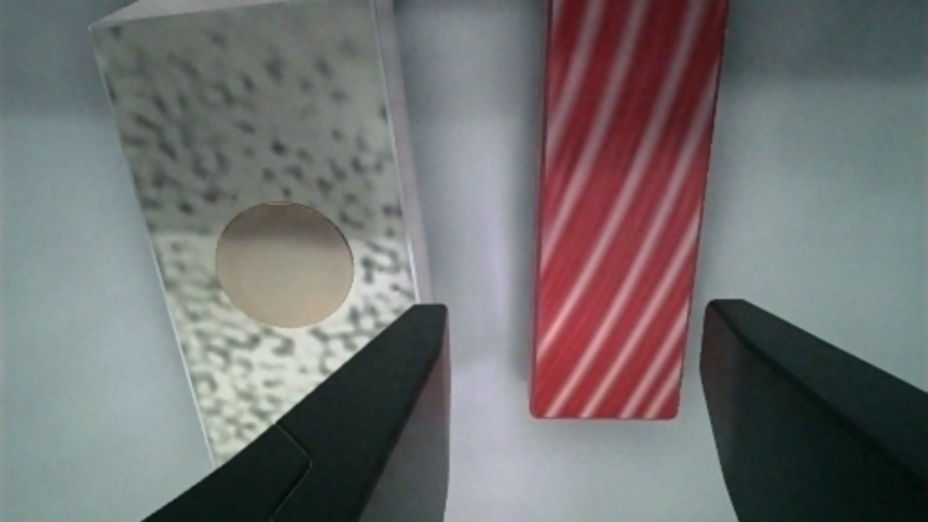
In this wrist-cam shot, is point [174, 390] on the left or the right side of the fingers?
Left.
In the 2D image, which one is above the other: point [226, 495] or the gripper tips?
The gripper tips.
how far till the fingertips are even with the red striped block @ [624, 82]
Approximately 3.4 cm.
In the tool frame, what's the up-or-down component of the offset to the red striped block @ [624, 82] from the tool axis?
Up 2.3 cm.
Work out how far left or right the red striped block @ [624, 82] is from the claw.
Right 0.9 cm.
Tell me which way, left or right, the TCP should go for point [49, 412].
Left.
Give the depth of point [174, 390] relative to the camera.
Approximately 16.3 cm.
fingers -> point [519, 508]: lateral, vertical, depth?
Left 0.3 cm; down 6.2 cm; forward 4.3 cm.
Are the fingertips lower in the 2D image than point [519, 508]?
No.
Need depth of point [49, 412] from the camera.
Approximately 16.5 cm.
